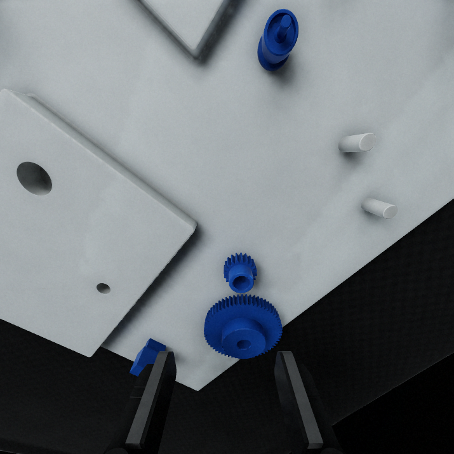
The left/right displacement of the small blue cylinder at [287, 25] relative to the tool tip is 0.023 meters to the right.
Along the gripper's pointing direction, the small blue cylinder at [287, 25] lies ahead of the fingertips by 0.030 meters.
In the wrist camera image, the vertical offset of the small blue cylinder at [287, 25] from the gripper's pointing line is 0.146 meters up.
The planar move that aligns the end effector with the spot at [11, 25] is 0.095 meters to the left and 0.156 meters up.
In the plane perpendicular to the gripper's axis, the tool must move to align with the spot at [94, 25] by 0.058 meters to the left and 0.156 meters up.
The approach depth from the fingertips to the spot at [11, 25] is about 0.052 meters.
For the fingers to line up with the spot at [131, 349], the hand should shift 0.087 meters to the left.
The spot at [131, 349] lies ahead of the gripper tips, along the gripper axis, by 0.054 meters.
